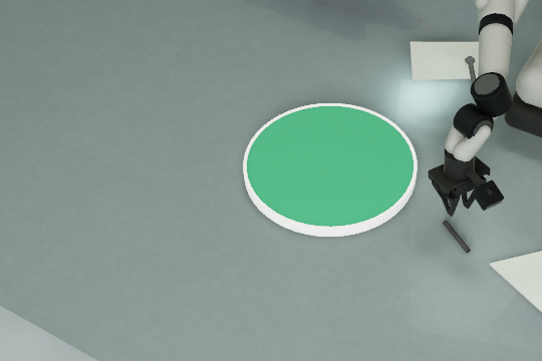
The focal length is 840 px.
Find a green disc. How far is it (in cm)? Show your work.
Pixel: (304, 168)
Opposite edges: (242, 169), (417, 169)
Apparent size = 417 − 242 = 175 px
Physical size ≈ 37.3 cm
Depth = focal length × physical size / apparent size = 840 × 37.3 / 175 = 179.0 cm
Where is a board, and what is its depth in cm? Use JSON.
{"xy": [434, 64], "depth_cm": 205.8}
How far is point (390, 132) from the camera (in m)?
1.87
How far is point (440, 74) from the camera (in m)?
2.03
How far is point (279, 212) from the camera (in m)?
1.72
